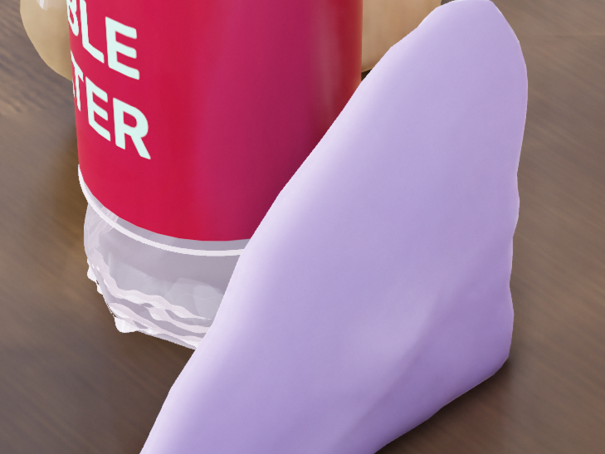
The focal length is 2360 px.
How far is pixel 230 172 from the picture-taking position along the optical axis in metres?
0.54

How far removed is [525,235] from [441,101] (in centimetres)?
12.1

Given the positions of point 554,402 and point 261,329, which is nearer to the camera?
point 261,329

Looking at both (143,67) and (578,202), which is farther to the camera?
(578,202)

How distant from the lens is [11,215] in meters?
0.62

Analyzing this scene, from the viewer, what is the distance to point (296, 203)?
496 mm

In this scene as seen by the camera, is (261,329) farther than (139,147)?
No

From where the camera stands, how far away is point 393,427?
1.819 feet

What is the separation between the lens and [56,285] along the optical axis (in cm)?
60.4

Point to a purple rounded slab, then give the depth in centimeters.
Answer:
[320, 344], 51.5 centimeters

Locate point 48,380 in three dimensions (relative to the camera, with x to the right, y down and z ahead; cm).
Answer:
(-6.2, 3.7, 57.7)

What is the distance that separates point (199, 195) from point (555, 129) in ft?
0.47

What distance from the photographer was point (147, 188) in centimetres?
54.9

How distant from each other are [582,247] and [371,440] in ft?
0.32

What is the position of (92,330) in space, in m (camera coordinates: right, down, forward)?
(-0.052, 0.026, 0.591)

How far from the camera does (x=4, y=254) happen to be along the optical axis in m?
0.61

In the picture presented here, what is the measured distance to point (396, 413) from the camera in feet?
1.81

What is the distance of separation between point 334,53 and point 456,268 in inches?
2.20
